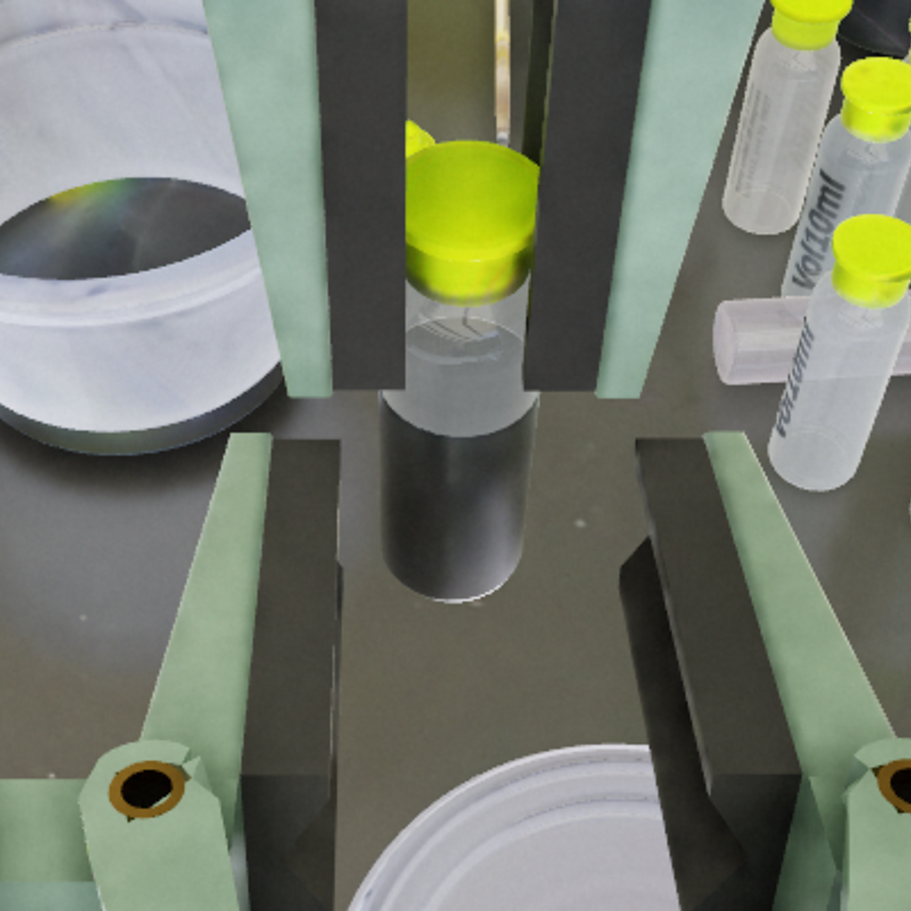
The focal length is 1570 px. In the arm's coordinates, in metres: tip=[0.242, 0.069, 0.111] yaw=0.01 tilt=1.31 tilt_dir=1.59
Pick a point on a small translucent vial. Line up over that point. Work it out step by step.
Small translucent vial: pixel (798, 115)
Where the gripper would land: (456, 905)
Error right in the image ≈ 0.077 m
Error up in the image ≈ 0.161 m
Image right, in the arm's axes = (cos(yaw), sin(yaw)) = (cos(0.01), sin(0.01)) = (1.000, 0.010)
Image up, in the arm's axes = (-sin(yaw), cos(yaw)) = (-0.010, 1.000)
Move = error right × image right + error up × image up = 0.077 × (1.000, 0.010) + 0.161 × (-0.010, 1.000) = (0.075, 0.162) m
New position = tip + move = (0.242, 0.069) + (0.075, 0.162) = (0.317, 0.231) m
Distance to move = √(0.075² + 0.162²) = 0.179 m
Already lined up (within 0.02 m)? 0.179 ≥ 0.02, so no
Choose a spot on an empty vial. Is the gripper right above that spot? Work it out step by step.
Empty vial: pixel (839, 374)
Where the gripper would land: (456, 905)
Error right in the image ≈ 0.072 m
Error up in the image ≈ 0.087 m
Image right, in the arm's axes = (cos(yaw), sin(yaw)) = (cos(0.01), sin(0.01)) = (1.000, 0.010)
Image up, in the arm's axes = (-sin(yaw), cos(yaw)) = (-0.010, 1.000)
Move = error right × image right + error up × image up = 0.072 × (1.000, 0.010) + 0.087 × (-0.010, 1.000) = (0.071, 0.088) m
New position = tip + move = (0.242, 0.069) + (0.071, 0.088) = (0.313, 0.157) m
Distance to move = √(0.071² + 0.088²) = 0.113 m
Lined up (within 0.02 m)? 0.113 ≥ 0.02, so no
